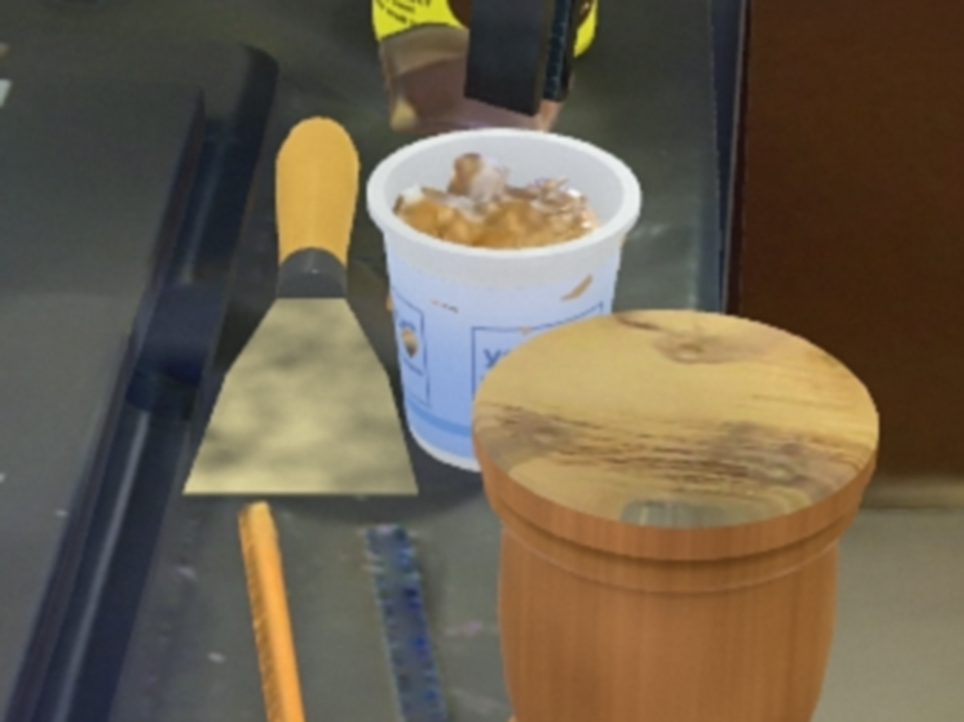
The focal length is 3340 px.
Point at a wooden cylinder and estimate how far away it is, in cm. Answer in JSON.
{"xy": [681, 692], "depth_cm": 74.4}
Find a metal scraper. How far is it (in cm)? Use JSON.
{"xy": [291, 442], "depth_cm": 93.3}
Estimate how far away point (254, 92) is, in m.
1.109
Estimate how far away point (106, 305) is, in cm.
95.4
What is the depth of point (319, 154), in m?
1.038
